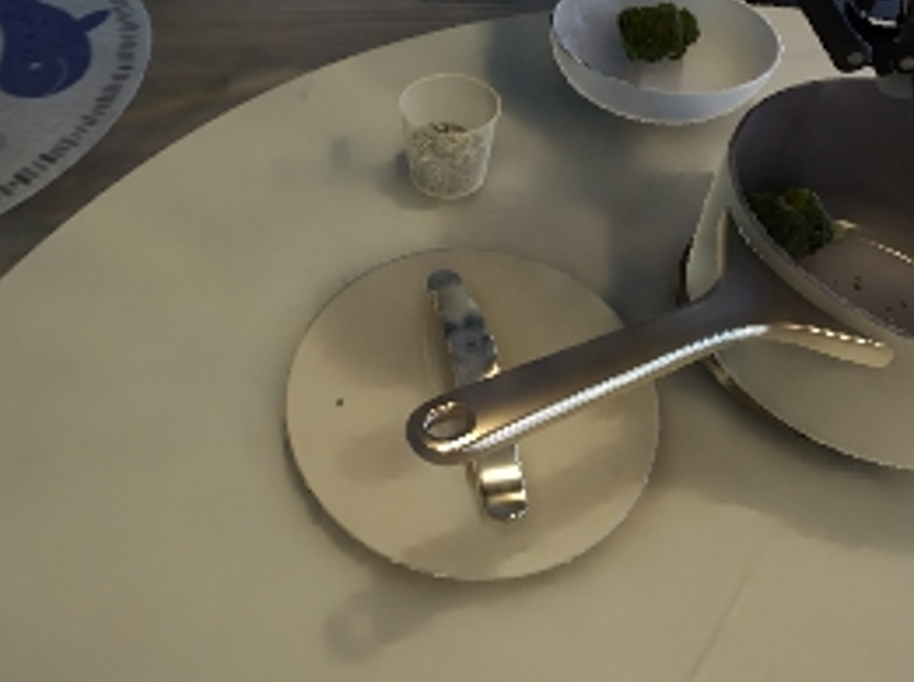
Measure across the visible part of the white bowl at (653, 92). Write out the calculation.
Actual size ≈ 18.0 cm
Edges: (554, 48), (780, 48)
Size in the image = 780 - 554 = 226 px
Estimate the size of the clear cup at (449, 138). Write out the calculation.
Actual size ≈ 9.0 cm
Edges: (449, 74), (449, 199)
Size in the image = 199 - 74 = 125 px
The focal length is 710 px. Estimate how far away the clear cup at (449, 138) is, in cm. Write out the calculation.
Distance from the camera = focal length × actual size / size in the image = 710 × 9.0 / 125 = 51.1 cm
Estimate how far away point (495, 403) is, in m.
0.248
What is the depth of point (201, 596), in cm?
32.9
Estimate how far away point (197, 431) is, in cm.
38.6
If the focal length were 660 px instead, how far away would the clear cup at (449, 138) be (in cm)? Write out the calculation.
Distance from the camera = focal length × actual size / size in the image = 660 × 9.0 / 125 = 47.5 cm
